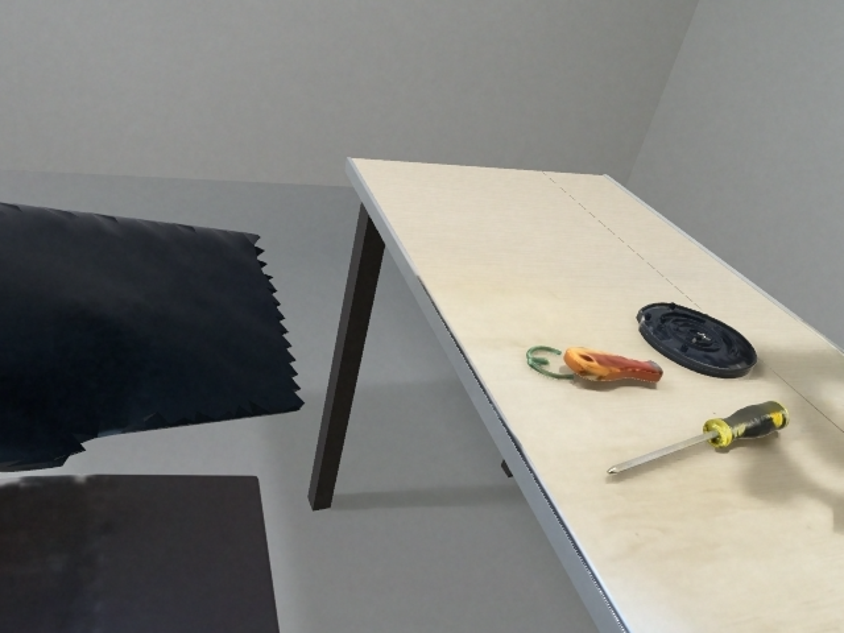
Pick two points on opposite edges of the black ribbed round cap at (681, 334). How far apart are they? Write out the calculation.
Real size ≈ 14.6 cm
Opposite edges: (637, 315), (752, 366)
Size in the image = sqrt((752 - 637)^2 + (366 - 315)^2) = 126 px
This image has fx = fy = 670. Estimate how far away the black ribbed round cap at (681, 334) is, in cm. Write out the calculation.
Depth = focal length * real size / size in the image = 670 * 14.6 / 126 = 77.6 cm
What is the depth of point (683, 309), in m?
0.890
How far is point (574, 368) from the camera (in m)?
0.692
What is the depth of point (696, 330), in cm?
83.8
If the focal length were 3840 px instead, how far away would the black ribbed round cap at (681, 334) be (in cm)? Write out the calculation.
Depth = focal length * real size / size in the image = 3840 * 14.6 / 126 = 445.0 cm
